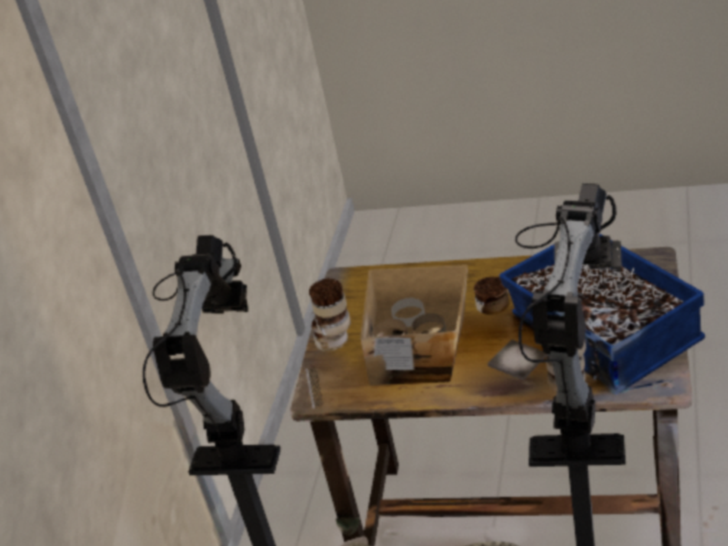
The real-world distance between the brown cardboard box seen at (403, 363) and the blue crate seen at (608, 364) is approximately 0.49 meters.
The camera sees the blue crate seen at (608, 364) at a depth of 2.67 meters.
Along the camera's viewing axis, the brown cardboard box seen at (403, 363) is 2.80 meters out.
